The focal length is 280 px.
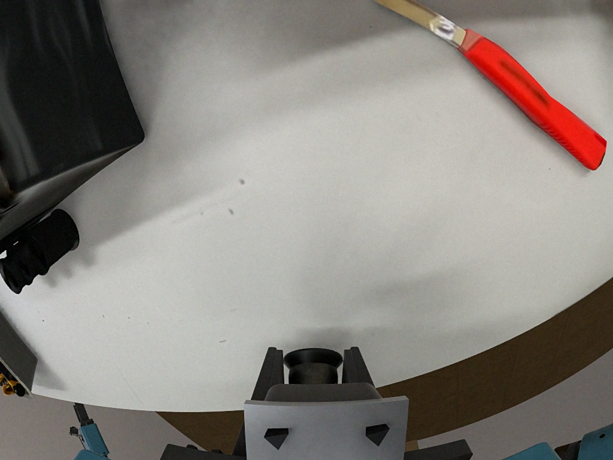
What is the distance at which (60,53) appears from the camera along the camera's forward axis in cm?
6.1

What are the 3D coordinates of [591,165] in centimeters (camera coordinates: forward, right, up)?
(9.6, 15.6, 3.5)

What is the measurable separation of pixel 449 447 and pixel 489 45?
14.4 cm

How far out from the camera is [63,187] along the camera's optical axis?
0.092 meters

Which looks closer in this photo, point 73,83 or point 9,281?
point 73,83

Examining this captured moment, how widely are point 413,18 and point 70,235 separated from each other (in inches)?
8.38

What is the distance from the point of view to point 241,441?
0.234 ft

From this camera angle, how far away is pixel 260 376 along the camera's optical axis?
107 mm

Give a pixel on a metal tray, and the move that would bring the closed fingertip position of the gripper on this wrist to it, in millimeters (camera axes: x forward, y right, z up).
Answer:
(24, 374), offset (63, -356, -112)

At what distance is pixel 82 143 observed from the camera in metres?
0.073

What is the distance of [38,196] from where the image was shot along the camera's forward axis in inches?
2.79

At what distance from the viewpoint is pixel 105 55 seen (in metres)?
0.087

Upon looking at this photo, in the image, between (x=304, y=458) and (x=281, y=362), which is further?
(x=281, y=362)

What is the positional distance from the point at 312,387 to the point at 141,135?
0.121 metres

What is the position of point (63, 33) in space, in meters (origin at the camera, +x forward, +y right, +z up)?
(0.061, -0.094, 0.076)

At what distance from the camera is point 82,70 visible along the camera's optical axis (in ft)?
0.242

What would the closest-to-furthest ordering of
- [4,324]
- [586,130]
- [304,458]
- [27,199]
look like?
[304,458] → [27,199] → [586,130] → [4,324]

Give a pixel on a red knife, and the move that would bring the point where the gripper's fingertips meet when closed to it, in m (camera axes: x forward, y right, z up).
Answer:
[518, 81], offset (-0.046, 0.087, 0.132)

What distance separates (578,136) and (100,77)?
224mm

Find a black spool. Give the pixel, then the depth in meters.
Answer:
(44, 247), 0.110 meters
